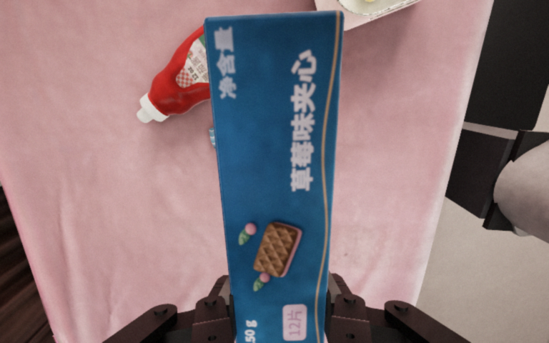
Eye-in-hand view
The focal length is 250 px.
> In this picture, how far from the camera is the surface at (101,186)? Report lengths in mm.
Around 414mm.
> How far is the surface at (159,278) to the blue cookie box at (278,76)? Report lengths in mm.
Around 507mm.
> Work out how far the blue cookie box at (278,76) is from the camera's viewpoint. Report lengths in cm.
Around 8cm.
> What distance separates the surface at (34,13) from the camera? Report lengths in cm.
Around 33cm.
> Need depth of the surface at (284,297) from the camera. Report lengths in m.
Around 0.11m.
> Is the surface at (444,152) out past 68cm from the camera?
No.
